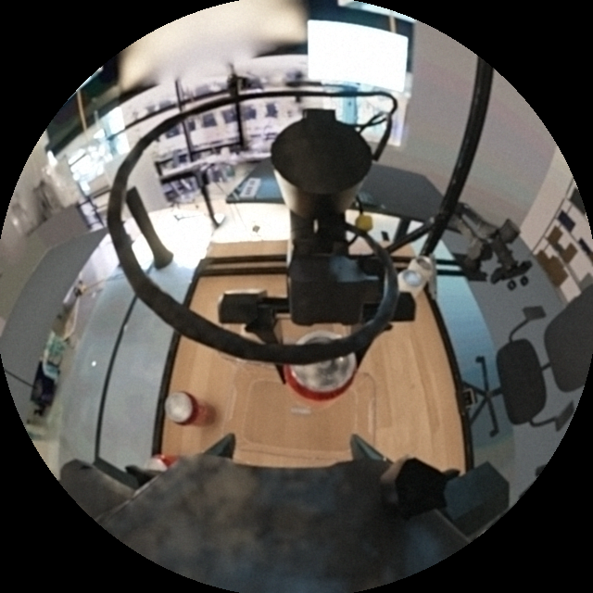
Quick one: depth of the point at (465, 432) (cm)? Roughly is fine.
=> 30
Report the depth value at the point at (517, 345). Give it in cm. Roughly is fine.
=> 67
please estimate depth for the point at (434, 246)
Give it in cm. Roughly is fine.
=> 51
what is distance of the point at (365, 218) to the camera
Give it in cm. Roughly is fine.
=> 12
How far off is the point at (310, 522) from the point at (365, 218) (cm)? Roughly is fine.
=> 14
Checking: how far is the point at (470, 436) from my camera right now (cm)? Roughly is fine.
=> 29
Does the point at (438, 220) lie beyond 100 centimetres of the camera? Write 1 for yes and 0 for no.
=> 0
